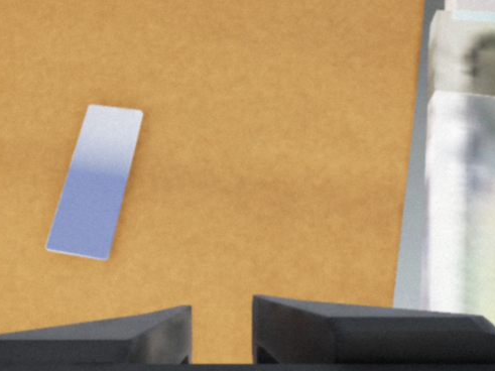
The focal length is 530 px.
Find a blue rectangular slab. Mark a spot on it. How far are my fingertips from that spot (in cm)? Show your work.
Where the fingertips would meet: at (221, 326), depth ≈ 13.1 cm
Blue rectangular slab: at (108, 149), depth ≈ 19.7 cm
Forward = object depth - fingertip depth = 19.7 - 13.1 = 6.6 cm
Right of the fingertips ≈ -4.2 cm
Down from the fingertips ≈ -4.6 cm
Distance = sqrt(forward^2 + right^2 + down^2) = sqrt(6.6^2 + (-4.2)^2 + (-4.6)^2) = 9.1 cm
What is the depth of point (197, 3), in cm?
22.1
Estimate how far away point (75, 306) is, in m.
0.180
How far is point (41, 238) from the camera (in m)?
0.189
